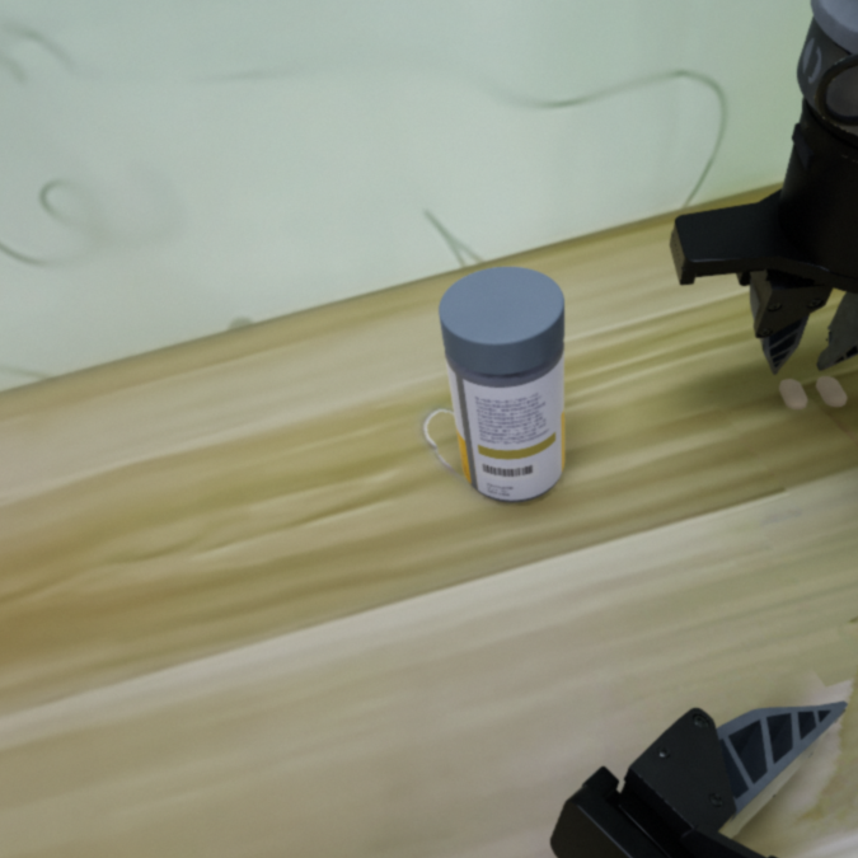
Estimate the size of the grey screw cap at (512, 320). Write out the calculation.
Physical span ~ 5.0 cm
Opposite edges: (440, 320), (564, 320)
Span in the image = 564 - 440 = 124 px
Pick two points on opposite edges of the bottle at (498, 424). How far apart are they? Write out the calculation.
Physical span ~ 4.9 cm
Opposite edges: (456, 428), (564, 420)
Span in the image = sqrt((564 - 456)**2 + (428 - 420)**2) = 108 px
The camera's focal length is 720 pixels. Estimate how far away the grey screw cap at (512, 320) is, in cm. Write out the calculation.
Depth = focal length * physical span / span in the image = 720 * 5.0 / 124 = 29.0 cm
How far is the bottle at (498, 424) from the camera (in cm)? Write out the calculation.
Depth = focal length * physical span / span in the image = 720 * 4.9 / 108 = 32.7 cm
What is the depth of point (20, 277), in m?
0.440
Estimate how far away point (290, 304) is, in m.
0.498
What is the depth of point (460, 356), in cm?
29.6
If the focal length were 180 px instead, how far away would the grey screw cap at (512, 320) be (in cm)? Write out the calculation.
Depth = focal length * physical span / span in the image = 180 * 5.0 / 124 = 7.3 cm
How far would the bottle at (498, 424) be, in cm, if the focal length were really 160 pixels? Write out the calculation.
Depth = focal length * physical span / span in the image = 160 * 4.9 / 108 = 7.3 cm
